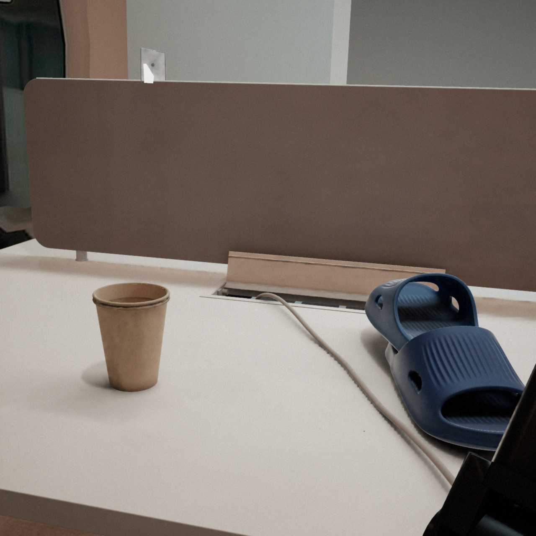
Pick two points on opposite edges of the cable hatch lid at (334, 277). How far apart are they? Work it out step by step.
Physical size ≈ 6.6 cm
Endpoints: (333, 298), (336, 260)
Size in pixels = sqrt((336 - 333)^2 + (298 - 260)^2) = 38 px
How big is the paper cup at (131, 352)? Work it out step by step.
Physical size ≈ 12.3 cm
Endpoints: (131, 282), (131, 391)
Size in pixels = 391 - 282 = 109 px
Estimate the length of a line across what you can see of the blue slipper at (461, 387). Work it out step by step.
Physical size ≈ 11.2 cm
Endpoints: (408, 410), (512, 367)
Size in pixels = sqrt((512 - 408)^2 + (410 - 367)^2) = 113 px
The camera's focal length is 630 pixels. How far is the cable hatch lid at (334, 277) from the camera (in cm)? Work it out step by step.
Depth = focal length * physical size / size in pixels = 630 * 6.6 / 38 = 109.4 cm
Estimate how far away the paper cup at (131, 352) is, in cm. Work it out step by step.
Depth = focal length * physical size / size in pixels = 630 * 12.3 / 109 = 71.1 cm
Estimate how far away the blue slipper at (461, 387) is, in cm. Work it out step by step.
Depth = focal length * physical size / size in pixels = 630 * 11.2 / 113 = 62.4 cm
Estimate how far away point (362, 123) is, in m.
1.036
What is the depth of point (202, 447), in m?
0.570
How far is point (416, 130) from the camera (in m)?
1.019
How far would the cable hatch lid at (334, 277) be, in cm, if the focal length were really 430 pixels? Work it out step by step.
Depth = focal length * physical size / size in pixels = 430 * 6.6 / 38 = 74.7 cm
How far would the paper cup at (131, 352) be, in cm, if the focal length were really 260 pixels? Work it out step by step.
Depth = focal length * physical size / size in pixels = 260 * 12.3 / 109 = 29.3 cm
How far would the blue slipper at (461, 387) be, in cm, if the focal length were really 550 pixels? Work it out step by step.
Depth = focal length * physical size / size in pixels = 550 * 11.2 / 113 = 54.5 cm
